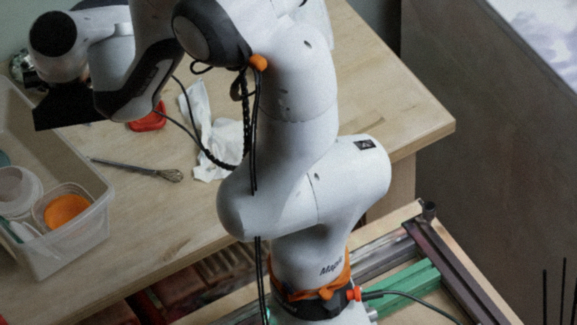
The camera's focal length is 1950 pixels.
Can you tell how far point (x=158, y=116) is from the camera?
3.29m.
Of point (x=532, y=296) and point (x=74, y=262), which sits deeper in the scene?
Point (x=532, y=296).
What's the depth to the small metal whisk located at (x=140, y=168)?
3.22m.
Please compute the straight-line distance between point (x=532, y=296) and the small metal whisk located at (x=140, y=168).
0.99m.
What depth does the camera see point (x=376, y=280) at?
3.13m.
Which is more close to camera, point (x=226, y=11) or point (x=502, y=69)?
Point (x=226, y=11).
Find the distance between point (x=191, y=191) and the camera.
3.20m.
Estimate the distance that separates point (x=74, y=262) and point (x=226, y=11).
0.75m.
